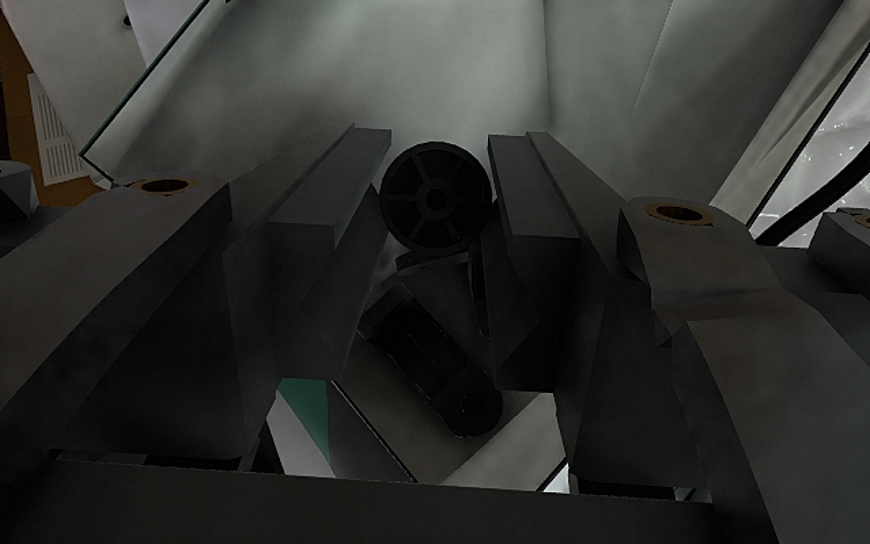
(1) What tool-frame translation puts the tip on the black bracket seen at column 462, row 377? Measure in inches.
Solution: The move is 0.4 inches to the right, 5.8 inches down and 5.3 inches forward.
